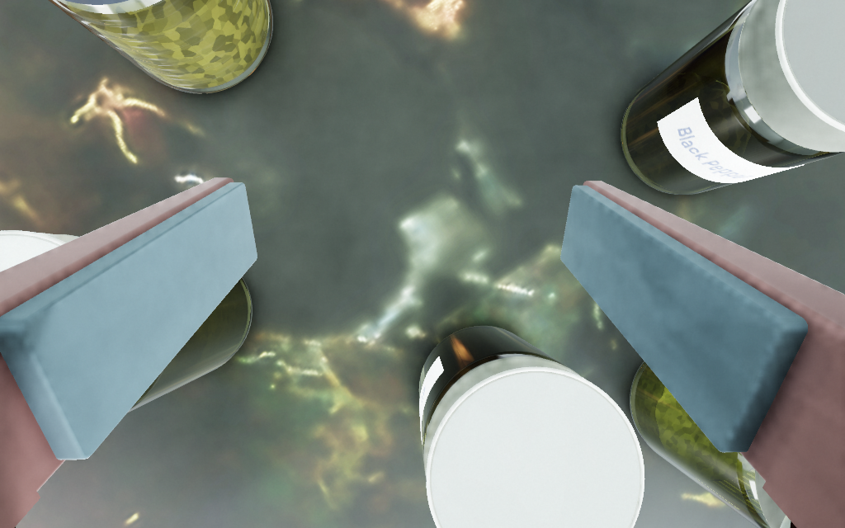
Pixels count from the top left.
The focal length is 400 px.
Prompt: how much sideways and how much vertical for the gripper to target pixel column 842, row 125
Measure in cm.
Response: About 15.5 centimeters to the right and 1.6 centimeters up.

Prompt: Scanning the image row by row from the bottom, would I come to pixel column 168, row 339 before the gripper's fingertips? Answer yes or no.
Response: Yes.

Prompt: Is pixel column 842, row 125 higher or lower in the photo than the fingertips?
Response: In the photo, pixel column 842, row 125 appears higher than the fingertips.

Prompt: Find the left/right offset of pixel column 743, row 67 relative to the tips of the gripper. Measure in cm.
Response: From here, 13.3 centimeters to the right.

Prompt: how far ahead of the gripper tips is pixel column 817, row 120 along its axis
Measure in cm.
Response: That'd be 4.5 centimeters.

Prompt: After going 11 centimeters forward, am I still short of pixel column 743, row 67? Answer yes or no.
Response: no

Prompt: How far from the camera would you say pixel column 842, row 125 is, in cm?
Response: 14.3 centimeters.

